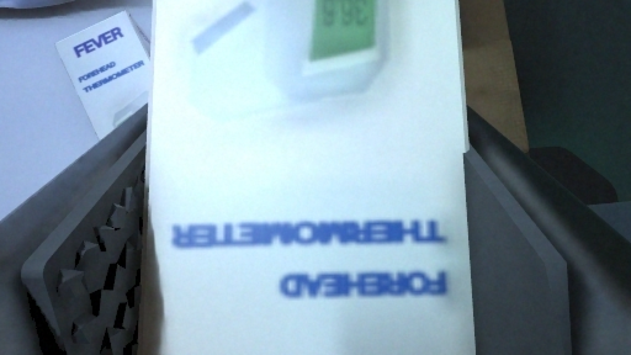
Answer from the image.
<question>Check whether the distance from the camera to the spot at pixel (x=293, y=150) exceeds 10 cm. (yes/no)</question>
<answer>No</answer>
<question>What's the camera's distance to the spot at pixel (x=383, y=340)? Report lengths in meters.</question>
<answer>Around 0.061 m.</answer>
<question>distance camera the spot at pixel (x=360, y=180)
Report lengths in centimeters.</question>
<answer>I'd say 6.4 cm.</answer>
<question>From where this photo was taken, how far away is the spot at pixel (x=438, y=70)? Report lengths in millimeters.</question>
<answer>67 mm from the camera.</answer>
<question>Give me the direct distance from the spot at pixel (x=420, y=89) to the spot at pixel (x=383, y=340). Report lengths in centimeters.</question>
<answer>My estimate is 3.5 cm.</answer>
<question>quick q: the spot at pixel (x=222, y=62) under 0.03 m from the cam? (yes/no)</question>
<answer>No</answer>
